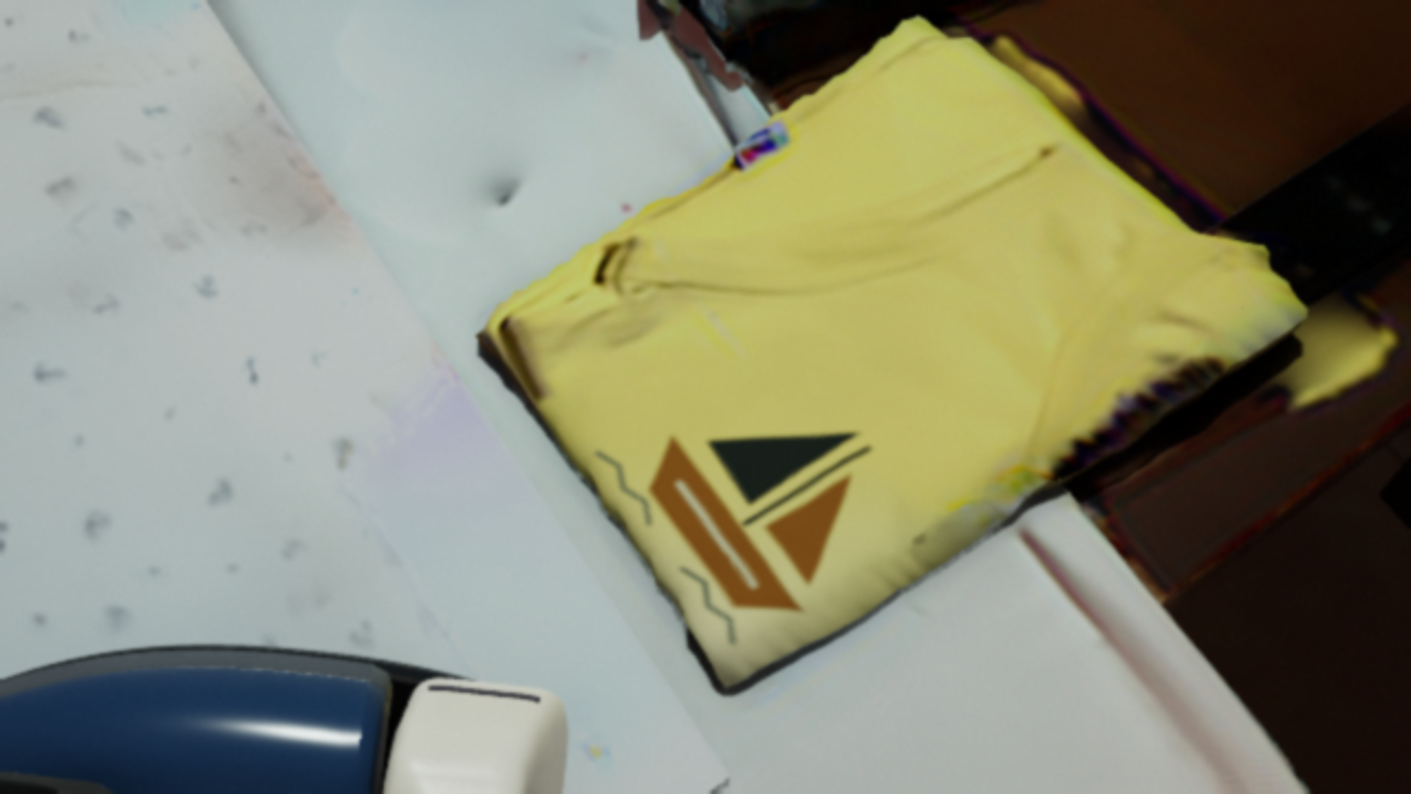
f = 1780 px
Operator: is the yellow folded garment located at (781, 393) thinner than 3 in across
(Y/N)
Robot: N
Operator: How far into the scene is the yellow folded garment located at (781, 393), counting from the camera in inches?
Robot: approx. 22.2 in
